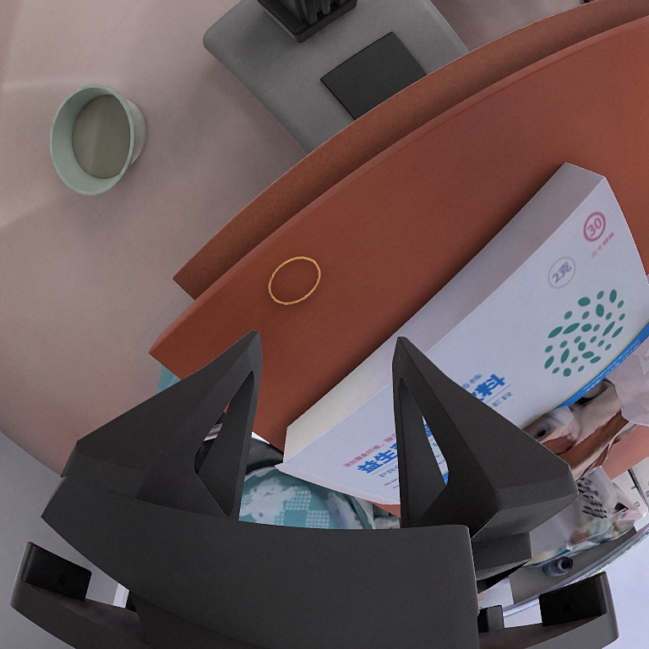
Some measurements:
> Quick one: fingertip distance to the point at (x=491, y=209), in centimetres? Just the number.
12.2
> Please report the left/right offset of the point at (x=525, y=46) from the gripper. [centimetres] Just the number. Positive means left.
-12.7
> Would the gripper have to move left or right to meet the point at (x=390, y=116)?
right
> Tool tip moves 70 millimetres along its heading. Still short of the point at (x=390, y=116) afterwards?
Yes.
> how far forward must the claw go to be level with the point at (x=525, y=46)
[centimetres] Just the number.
13.6
